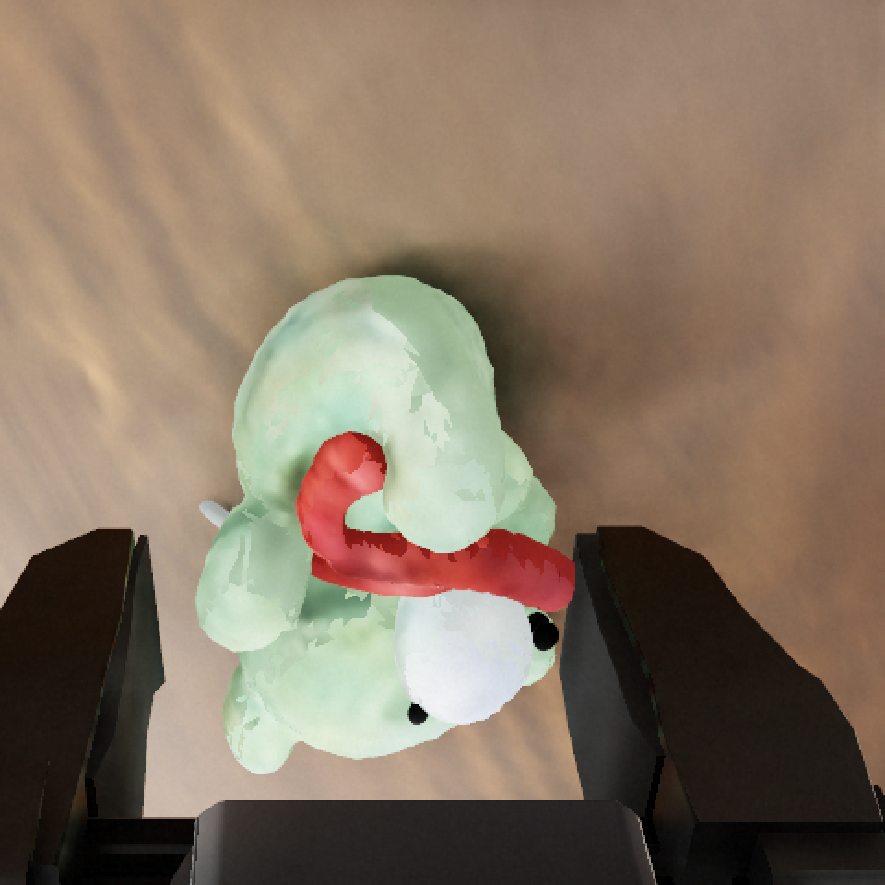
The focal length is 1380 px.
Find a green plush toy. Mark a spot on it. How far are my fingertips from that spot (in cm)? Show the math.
Where the fingertips would meet: pixel (357, 605), depth ≈ 16.1 cm
Green plush toy: pixel (417, 504), depth ≈ 13.3 cm
Forward = object depth - fingertip depth = 13.3 - 16.1 = -2.8 cm
Right of the fingertips ≈ 0.5 cm
Down from the fingertips ≈ -1.3 cm
Straight-line distance = sqrt(forward^2 + right^2 + down^2) = sqrt((-2.8)^2 + 0.5^2 + (-1.3)^2) = 3.1 cm
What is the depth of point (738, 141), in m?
0.151
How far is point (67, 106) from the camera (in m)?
0.149
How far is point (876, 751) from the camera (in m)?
0.206
